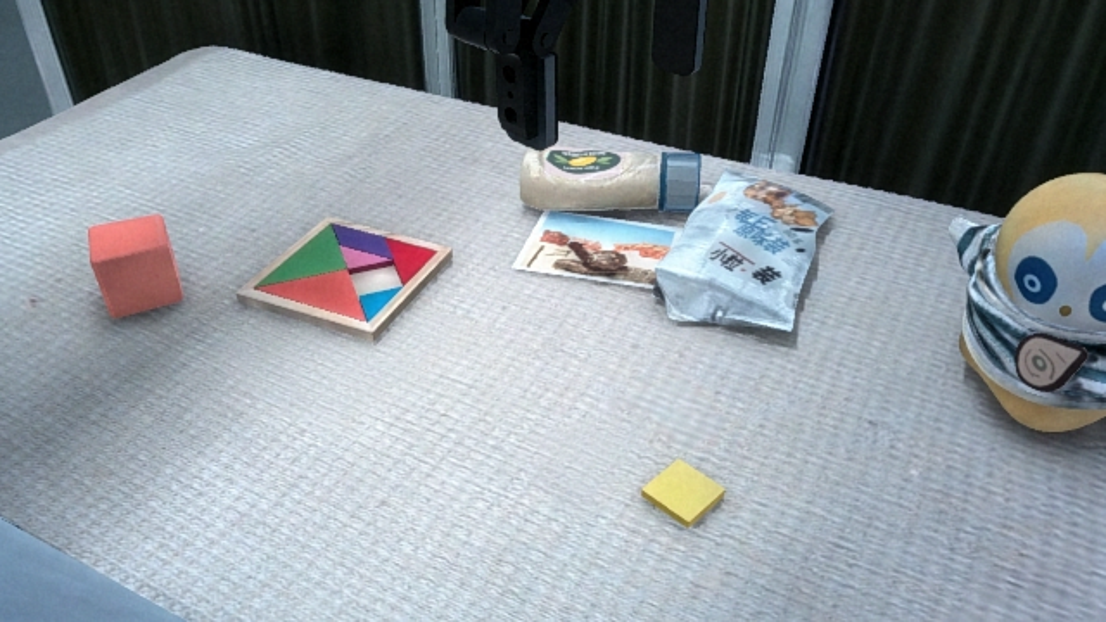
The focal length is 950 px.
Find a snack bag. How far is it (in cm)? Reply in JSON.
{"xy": [737, 256], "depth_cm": 71.7}
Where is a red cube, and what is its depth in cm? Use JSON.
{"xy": [127, 282], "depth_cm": 69.7}
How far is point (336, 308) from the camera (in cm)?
70.4
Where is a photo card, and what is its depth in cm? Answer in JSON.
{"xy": [633, 253], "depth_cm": 77.4}
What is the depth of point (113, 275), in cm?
68.9
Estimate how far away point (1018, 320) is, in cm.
57.7
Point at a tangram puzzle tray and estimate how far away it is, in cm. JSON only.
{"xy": [365, 282], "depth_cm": 74.1}
